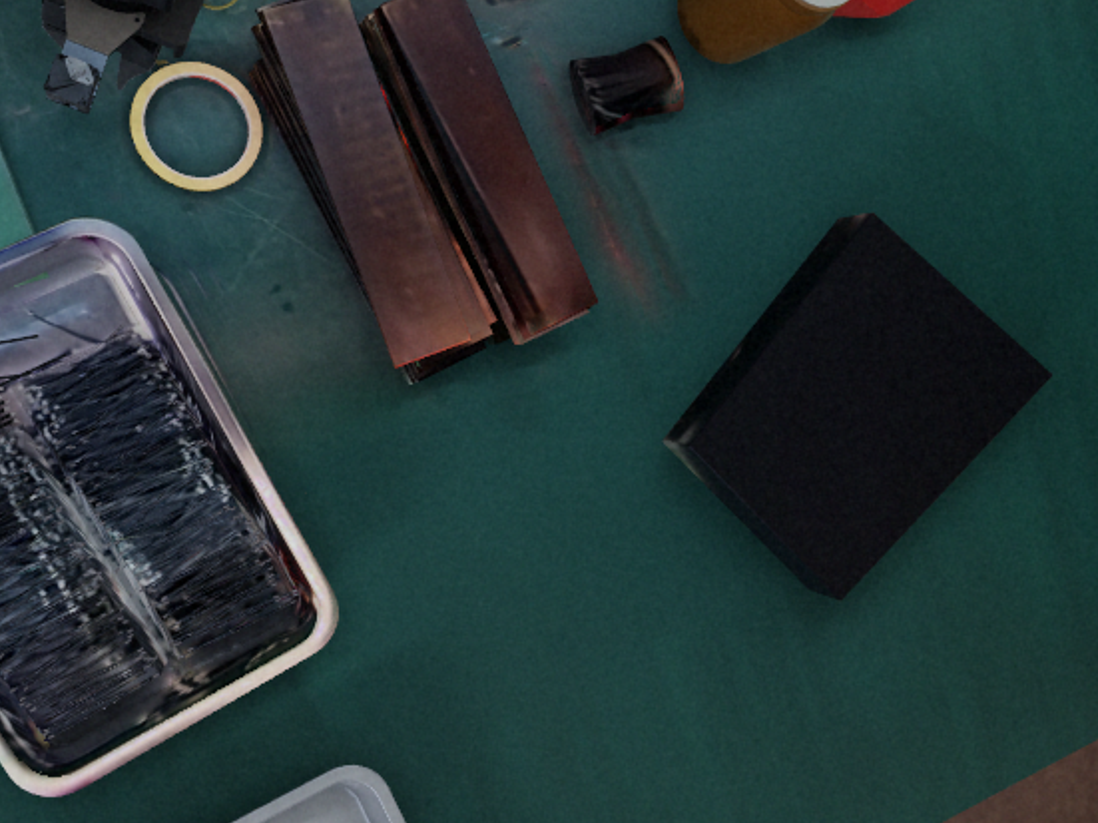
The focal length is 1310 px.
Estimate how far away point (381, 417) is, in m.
1.082
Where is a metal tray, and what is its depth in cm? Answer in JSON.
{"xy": [72, 315], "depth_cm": 98.6}
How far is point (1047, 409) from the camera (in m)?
1.333
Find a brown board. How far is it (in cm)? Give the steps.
Pixel: (387, 260)
Opposite edges: (303, 0), (430, 354)
Span in the image = sqrt((430 - 303)^2 + (354 - 0)^2) = 376 px
Real span: about 26.9 cm
Distance from the camera = focal length * real span / span in the image = 1310 * 26.9 / 376 = 93.7 cm
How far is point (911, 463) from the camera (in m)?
1.208
